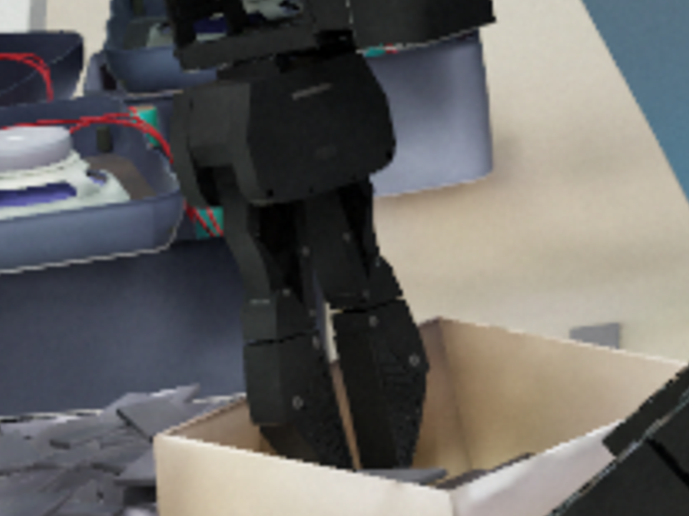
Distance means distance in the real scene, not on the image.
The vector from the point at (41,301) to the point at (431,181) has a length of 1.5 ft.
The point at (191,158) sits 7.1 ft from the camera.
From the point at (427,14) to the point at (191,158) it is 0.5 ft.
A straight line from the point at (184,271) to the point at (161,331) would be 0.1 ft long.
